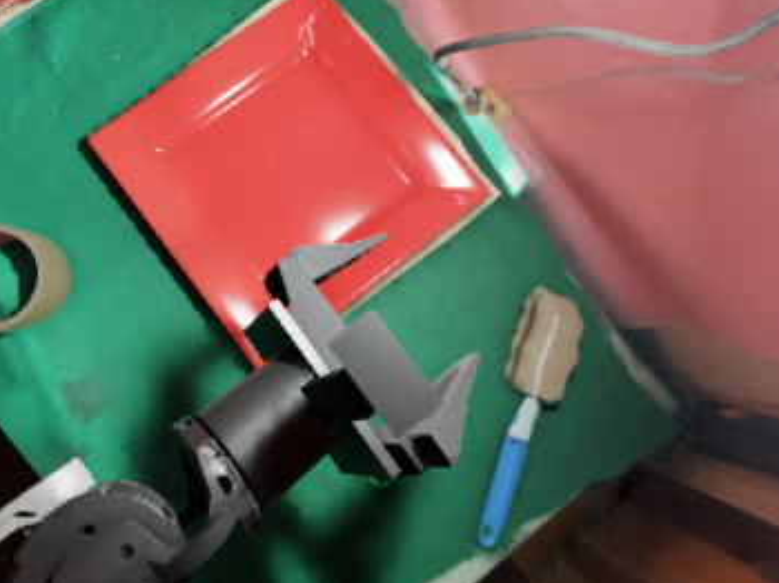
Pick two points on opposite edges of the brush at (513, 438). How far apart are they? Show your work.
True size ≈ 22.1 cm
Opposite edges: (478, 544), (561, 295)
Size in the image = √((561 − 478)² + (544 − 295)²) = 262 px
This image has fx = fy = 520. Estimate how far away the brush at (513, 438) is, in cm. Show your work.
Distance from the camera = focal length × true size ÷ size in the image = 520 × 22.1 ÷ 262 = 43.9 cm
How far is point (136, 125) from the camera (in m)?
0.461
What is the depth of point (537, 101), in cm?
44.7
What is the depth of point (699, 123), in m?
0.327
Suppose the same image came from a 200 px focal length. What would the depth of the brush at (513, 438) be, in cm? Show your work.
Distance from the camera = focal length × true size ÷ size in the image = 200 × 22.1 ÷ 262 = 16.9 cm
